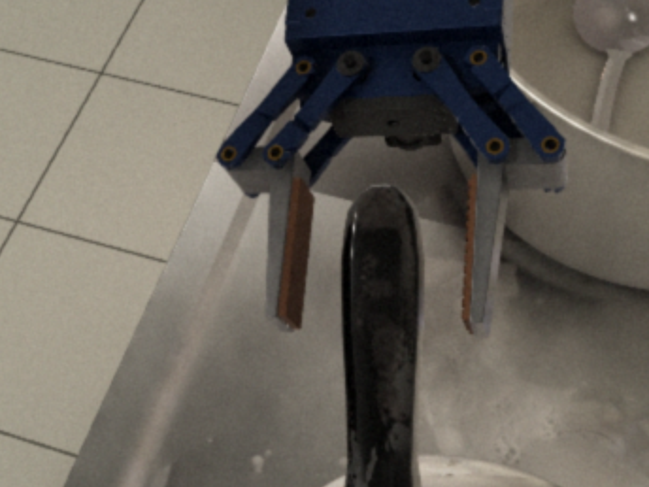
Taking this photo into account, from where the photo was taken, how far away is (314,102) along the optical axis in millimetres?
368

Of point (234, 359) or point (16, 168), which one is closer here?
point (234, 359)

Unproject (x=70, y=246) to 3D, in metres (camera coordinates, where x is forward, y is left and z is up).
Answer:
(1.950, 0.508, -0.005)

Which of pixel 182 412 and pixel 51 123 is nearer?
pixel 182 412

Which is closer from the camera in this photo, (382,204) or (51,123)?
(382,204)

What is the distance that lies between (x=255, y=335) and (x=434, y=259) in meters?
0.173

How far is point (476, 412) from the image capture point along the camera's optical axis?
2.591ft

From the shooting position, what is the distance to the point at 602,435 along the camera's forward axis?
2.562 ft

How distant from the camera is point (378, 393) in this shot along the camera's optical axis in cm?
33.9

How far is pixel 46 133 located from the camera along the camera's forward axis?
2.113 meters

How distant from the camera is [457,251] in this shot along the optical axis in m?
0.875

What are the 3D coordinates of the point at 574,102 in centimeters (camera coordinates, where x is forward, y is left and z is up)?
(97.0, -24.0, 13.5)

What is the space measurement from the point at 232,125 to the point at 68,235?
1.114 meters

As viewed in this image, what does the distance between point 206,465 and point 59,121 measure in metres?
1.519

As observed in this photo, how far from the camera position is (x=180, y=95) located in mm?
2177

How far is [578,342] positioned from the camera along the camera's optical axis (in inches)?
32.54

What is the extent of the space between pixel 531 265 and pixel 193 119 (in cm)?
138.2
